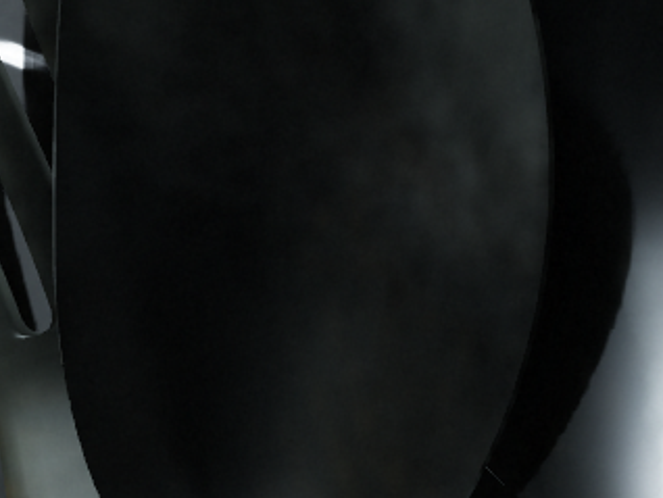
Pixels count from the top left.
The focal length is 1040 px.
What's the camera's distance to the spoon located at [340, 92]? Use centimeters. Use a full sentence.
The spoon located at [340, 92] appears at a camera distance of 7.1 centimeters.
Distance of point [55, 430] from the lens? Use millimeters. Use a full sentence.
In this image, the depth of point [55, 430] is roughly 87 millimeters.
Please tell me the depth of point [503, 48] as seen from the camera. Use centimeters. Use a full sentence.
Point [503, 48] is at a depth of 6.2 centimeters.
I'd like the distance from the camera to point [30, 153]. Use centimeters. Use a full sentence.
Measured from the camera, point [30, 153] is 8.5 centimeters away.
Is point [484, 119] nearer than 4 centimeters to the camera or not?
no
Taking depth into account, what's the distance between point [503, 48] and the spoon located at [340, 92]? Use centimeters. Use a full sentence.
A string stretched from point [503, 48] to the spoon located at [340, 92] would measure 1.4 centimeters.
